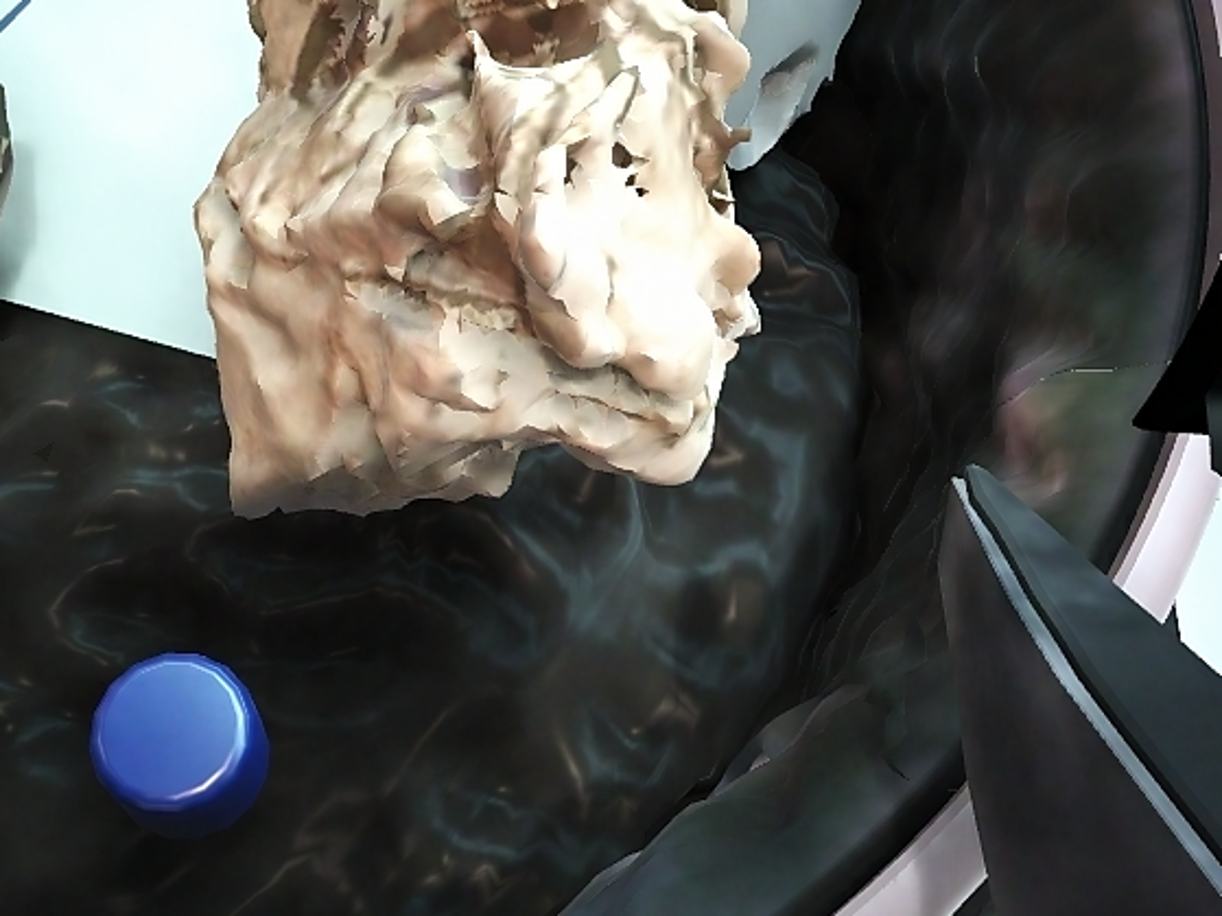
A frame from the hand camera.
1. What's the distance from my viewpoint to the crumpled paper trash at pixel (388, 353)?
14.1 cm.
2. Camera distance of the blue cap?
16.6 cm.
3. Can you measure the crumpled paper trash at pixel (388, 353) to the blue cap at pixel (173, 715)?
5.2 cm.
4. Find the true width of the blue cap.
1.7 cm.
